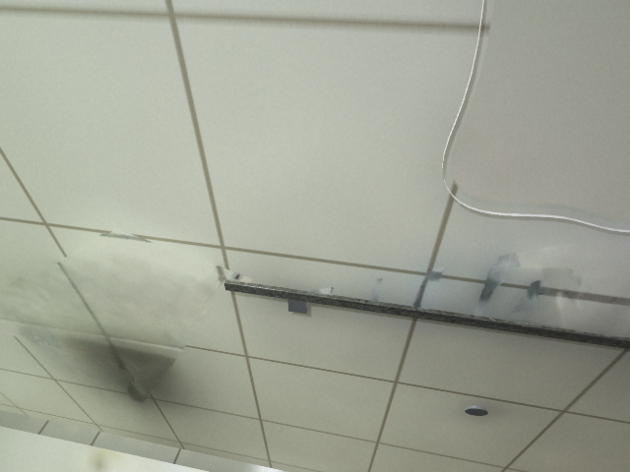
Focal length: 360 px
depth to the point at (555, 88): 31.7 cm
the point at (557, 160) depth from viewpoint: 35.7 cm
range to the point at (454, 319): 51.8 cm
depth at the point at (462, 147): 36.6 cm
